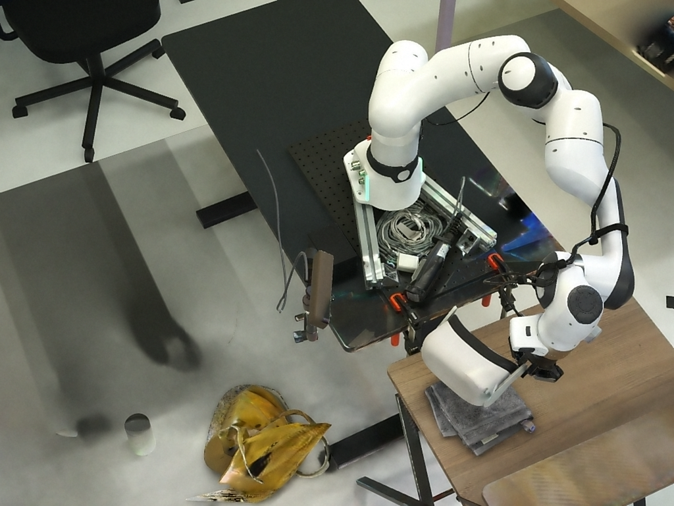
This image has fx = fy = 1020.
Q1. What's farther from the viewpoint: the headset located at (440,350) or the yellow bag located at (265,435)?
A1. the yellow bag

Q2. Tell me the distance from the camera to pixel (465,273). A rough figure will do. Spell it out.
A2. two hundred forty-one centimetres

Q3. Estimate the true distance between the headset located at (440,350) and the yellow bag located at (265,435). A rough figure will do. Spell it out.
A3. seventy-five centimetres

Q4. From where this photo was taken, how far away is pixel (301,355)? A rough figure will do. Spell it out.
A4. three hundred sixteen centimetres

Q5. Estimate how far from the lens pixel (522,443) is. A rough figure will do. Spell it out.
A5. two hundred nineteen centimetres

Q6. Say the depth of pixel (90,179). A rough figure will do. Spell it out.
A6. three hundred sixty-one centimetres

